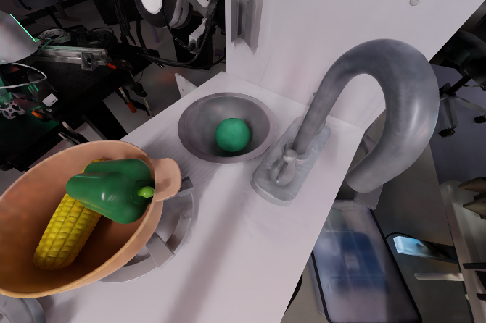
> Tell me if the green ball would slide into a 3 centimetres opening without touching the sides. (yes/no)
no
> distance camera the green ball
Write numbers in words.
twenty-nine centimetres
> Which of the two, the corn cob or the tap spout, is further from the camera?
the corn cob
> depth from camera for the green pepper
Write numbers in words.
twelve centimetres
